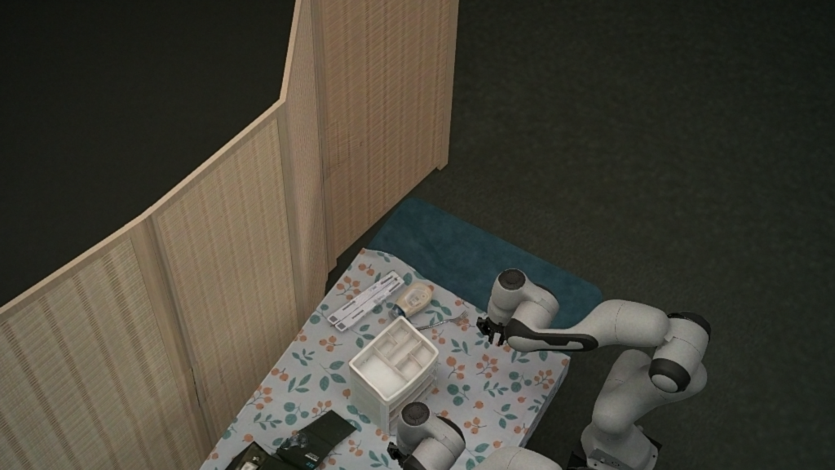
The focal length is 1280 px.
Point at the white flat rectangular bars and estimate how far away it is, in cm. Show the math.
Position in the image: (350, 311)
Endpoints: (335, 325), (401, 278)
Span in the image = √((401 − 335)² + (325 − 278)²) = 81 px
Physical span ≈ 26.2 cm
Depth = focal length × physical span ÷ span in the image = 1280 × 26.2 ÷ 81 = 414.0 cm
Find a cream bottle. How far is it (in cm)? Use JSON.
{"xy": [421, 294], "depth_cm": 394.9}
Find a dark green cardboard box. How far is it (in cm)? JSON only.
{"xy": [309, 447], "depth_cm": 370.9}
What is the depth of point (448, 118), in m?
4.91
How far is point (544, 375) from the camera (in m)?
3.86
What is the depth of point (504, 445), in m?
3.74
